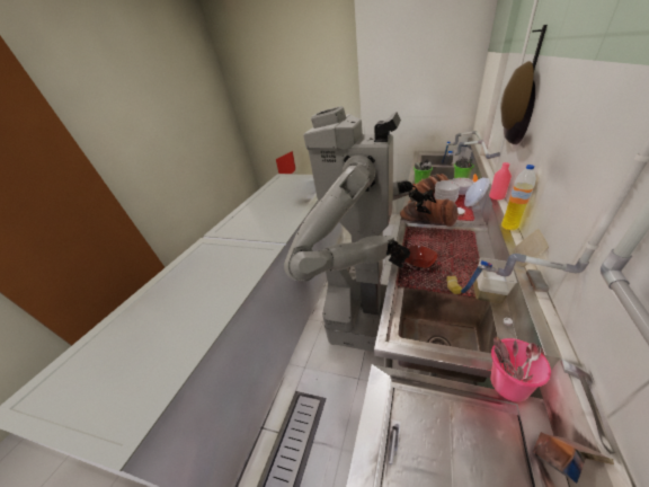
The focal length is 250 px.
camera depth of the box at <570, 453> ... 52 cm
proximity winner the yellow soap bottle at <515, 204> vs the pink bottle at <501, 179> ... The yellow soap bottle
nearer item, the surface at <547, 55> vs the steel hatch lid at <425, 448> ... The steel hatch lid at <425, 448>
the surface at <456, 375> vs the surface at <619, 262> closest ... The surface at <619, 262>
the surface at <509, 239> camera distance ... 117 cm
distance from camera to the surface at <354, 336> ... 177 cm
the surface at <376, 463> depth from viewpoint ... 72 cm
